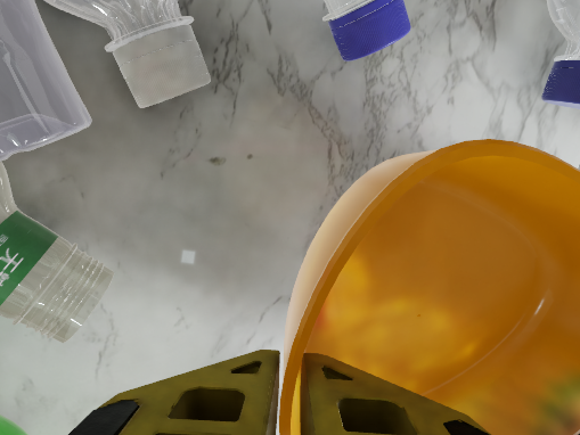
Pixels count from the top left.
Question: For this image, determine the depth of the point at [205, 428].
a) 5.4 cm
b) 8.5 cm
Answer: a)

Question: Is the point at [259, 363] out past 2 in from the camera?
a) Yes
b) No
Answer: a)

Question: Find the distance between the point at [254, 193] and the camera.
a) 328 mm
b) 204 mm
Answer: b)

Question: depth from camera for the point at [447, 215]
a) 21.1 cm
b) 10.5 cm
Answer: b)

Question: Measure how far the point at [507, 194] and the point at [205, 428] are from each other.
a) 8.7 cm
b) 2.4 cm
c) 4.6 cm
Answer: a)

